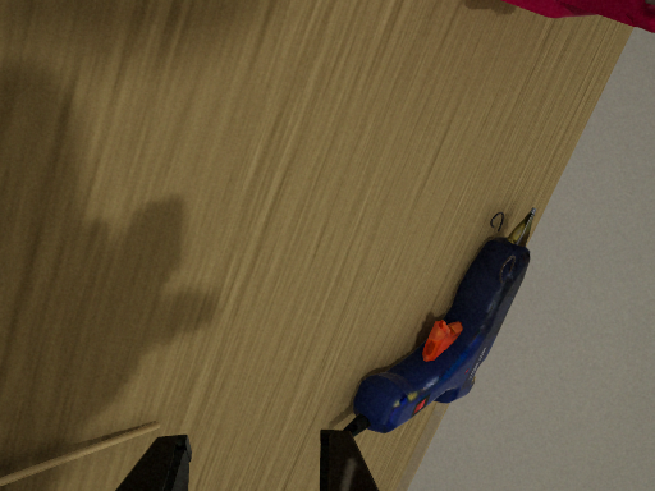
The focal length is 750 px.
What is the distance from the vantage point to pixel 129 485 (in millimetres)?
107

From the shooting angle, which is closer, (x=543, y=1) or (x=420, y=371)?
(x=543, y=1)

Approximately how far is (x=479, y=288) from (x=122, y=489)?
0.385 meters

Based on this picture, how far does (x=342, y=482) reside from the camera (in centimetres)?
10.5

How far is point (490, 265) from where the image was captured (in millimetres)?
470

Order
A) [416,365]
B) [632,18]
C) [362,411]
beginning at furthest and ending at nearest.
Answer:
[416,365] > [362,411] > [632,18]

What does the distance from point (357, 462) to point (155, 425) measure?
0.207 meters

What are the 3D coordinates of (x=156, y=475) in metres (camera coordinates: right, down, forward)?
(-0.025, 0.033, 0.109)

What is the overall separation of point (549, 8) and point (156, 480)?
230mm

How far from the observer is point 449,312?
48.7cm

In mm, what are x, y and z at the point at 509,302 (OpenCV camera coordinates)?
(117, 36, 483)

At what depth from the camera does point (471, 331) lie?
1.560ft

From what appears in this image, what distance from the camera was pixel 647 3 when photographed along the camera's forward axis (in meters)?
0.254

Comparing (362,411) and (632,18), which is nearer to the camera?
(632,18)

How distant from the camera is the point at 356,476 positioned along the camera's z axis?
0.106 metres

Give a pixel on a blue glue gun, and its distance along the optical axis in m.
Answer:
(374, 409), 0.427 m

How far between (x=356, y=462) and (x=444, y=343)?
0.360 m

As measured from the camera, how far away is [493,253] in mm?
472
